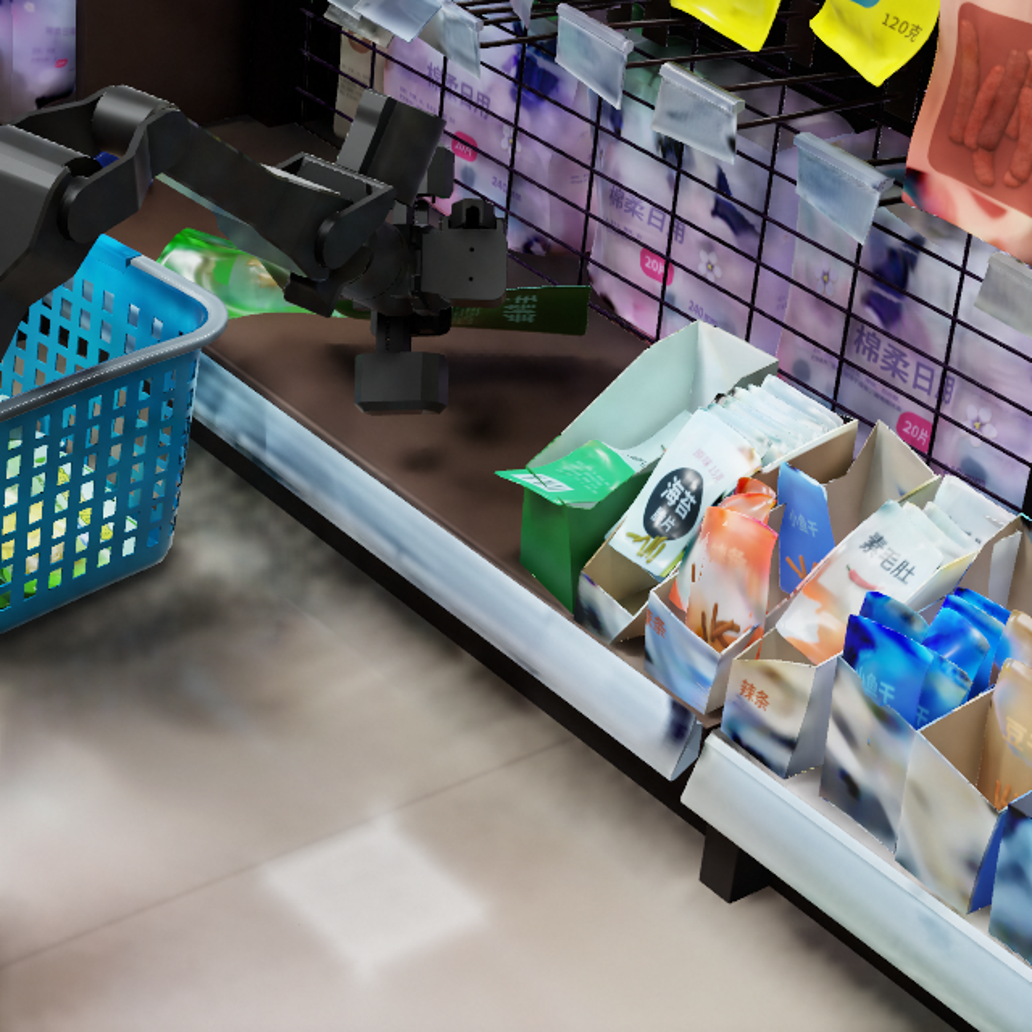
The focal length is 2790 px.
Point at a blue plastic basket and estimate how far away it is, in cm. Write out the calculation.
Position in the image: (162, 357)
Edge pixels: (46, 612), (137, 251)
Size in the image = sqrt((137 - 46)^2 + (612 - 251)^2) = 372 px
True size ≈ 27.3 cm
Distance from the camera = focal length * true size / size in the image = 2790 * 27.3 / 372 = 204.8 cm
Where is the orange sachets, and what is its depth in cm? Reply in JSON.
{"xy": [729, 534], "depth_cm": 168.2}
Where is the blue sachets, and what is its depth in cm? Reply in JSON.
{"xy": [926, 692], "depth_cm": 159.9}
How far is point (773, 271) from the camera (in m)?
2.007
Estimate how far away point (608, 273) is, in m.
2.178
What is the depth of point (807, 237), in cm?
197.2
